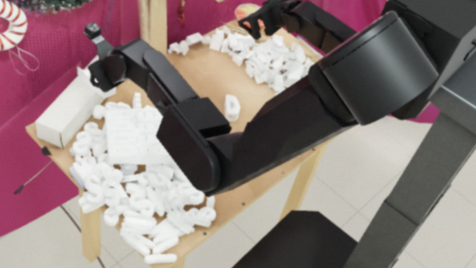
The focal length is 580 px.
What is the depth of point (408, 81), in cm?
71.9
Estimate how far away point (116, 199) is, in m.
1.229
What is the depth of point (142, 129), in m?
1.320
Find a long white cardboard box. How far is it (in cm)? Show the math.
Position in the image: (66, 115)
Endpoints: (53, 102), (81, 126)
Size in pixels = sqrt((81 - 53)^2 + (126 - 102)^2) = 37 px
Physical size ≈ 8.6 cm
Distance from the camera = focal length * physical size / size in pixels = 580 * 8.6 / 37 = 134.8 cm
